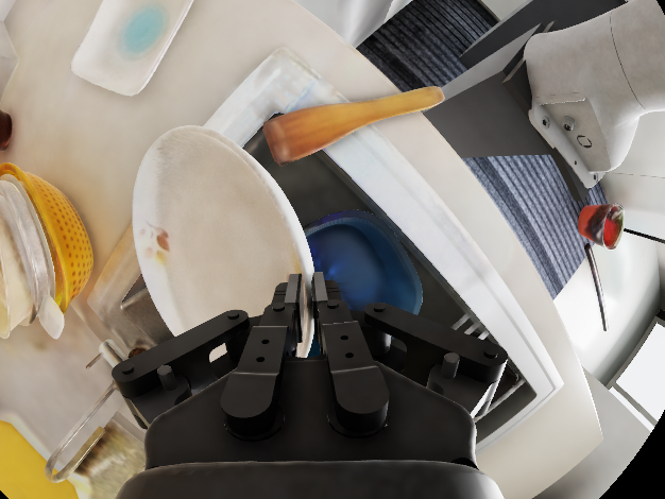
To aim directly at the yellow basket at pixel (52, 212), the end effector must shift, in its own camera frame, up.
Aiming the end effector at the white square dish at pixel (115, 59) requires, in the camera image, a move up.
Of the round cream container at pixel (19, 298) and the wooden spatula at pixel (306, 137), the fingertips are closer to the wooden spatula.
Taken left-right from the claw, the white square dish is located 25 centimetres to the left.
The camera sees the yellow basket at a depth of 25 centimetres.
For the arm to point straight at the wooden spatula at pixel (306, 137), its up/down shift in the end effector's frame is 10 centimetres up.
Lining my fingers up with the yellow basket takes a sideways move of 31 centimetres to the left.
